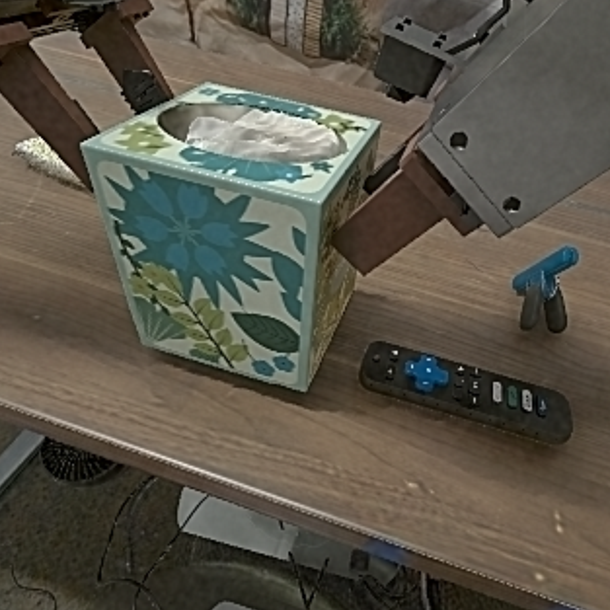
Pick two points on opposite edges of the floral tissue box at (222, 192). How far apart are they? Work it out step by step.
True span ~ 16.2 cm
Edge pixels: (185, 358), (245, 91)
Apparent span = sqrt((245 - 185)**2 + (358 - 91)**2) = 274 px
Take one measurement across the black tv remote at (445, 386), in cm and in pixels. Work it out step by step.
True span ~ 14.0 cm
Edge pixels: (360, 361), (572, 423)
Apparent span = sqrt((572 - 360)**2 + (423 - 361)**2) = 221 px
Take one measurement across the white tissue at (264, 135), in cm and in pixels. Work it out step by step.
True span ~ 7.9 cm
Edge pixels: (189, 129), (338, 142)
Apparent span = sqrt((338 - 189)**2 + (142 - 129)**2) = 150 px
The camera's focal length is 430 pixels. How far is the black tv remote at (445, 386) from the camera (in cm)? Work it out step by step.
Depth = focal length * true span / apparent span = 430 * 14.0 / 221 = 27.2 cm
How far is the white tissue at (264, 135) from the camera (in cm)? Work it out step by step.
Depth = focal length * true span / apparent span = 430 * 7.9 / 150 = 22.6 cm
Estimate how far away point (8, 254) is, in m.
0.342
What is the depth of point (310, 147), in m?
0.216
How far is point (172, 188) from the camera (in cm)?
19.2
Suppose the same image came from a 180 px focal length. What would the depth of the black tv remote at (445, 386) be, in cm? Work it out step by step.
Depth = focal length * true span / apparent span = 180 * 14.0 / 221 = 11.4 cm
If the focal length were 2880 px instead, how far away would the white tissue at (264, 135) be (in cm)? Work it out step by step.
Depth = focal length * true span / apparent span = 2880 * 7.9 / 150 = 151.7 cm
